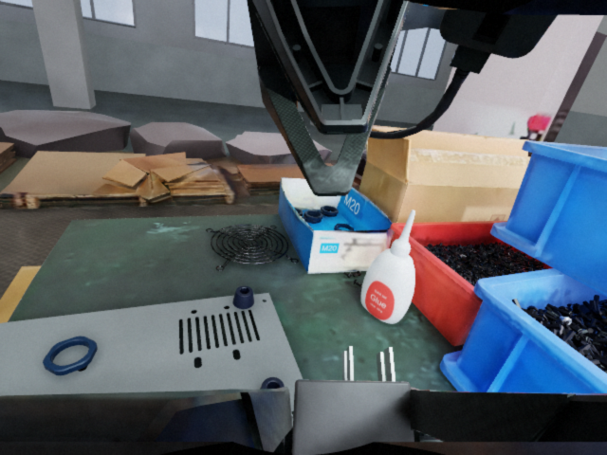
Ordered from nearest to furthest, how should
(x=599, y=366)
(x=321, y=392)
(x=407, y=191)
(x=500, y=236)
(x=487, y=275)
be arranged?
(x=321, y=392), (x=599, y=366), (x=500, y=236), (x=487, y=275), (x=407, y=191)

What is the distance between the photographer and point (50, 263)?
0.29 metres

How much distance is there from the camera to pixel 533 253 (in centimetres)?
24.2

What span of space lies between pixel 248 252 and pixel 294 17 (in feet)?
0.92

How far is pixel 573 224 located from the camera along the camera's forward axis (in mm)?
224

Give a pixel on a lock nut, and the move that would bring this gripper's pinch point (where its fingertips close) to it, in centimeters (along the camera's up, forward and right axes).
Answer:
(89, 356), offset (-3.1, 11.1, -14.7)

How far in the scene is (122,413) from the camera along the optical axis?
0.02m

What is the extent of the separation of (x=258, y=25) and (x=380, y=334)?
24.2 cm

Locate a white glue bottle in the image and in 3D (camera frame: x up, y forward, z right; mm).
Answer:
(390, 303), at (-66, 269, 76)

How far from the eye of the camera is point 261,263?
330 mm

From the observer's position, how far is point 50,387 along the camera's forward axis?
0.18 metres

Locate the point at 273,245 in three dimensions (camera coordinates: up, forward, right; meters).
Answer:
(-0.023, 0.376, -0.036)

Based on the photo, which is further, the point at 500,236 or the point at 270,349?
the point at 500,236

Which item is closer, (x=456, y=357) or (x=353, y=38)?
(x=353, y=38)

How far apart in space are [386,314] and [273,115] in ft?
0.66

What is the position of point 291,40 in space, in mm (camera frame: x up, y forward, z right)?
(63, 104, -4)

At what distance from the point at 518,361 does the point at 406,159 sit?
22.0cm

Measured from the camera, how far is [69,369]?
18.8 cm

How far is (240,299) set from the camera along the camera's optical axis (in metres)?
0.26
